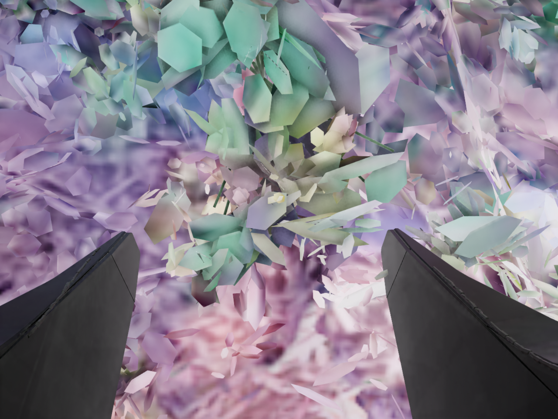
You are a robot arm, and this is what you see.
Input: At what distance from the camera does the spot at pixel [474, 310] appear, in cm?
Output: 9.1
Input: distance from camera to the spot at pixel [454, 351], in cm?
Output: 9.9
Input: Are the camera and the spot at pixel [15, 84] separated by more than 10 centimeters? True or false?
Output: True.
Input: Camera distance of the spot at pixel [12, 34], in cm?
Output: 24.3
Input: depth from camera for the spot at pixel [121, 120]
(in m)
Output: 0.251
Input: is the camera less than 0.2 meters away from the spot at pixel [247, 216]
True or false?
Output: True.
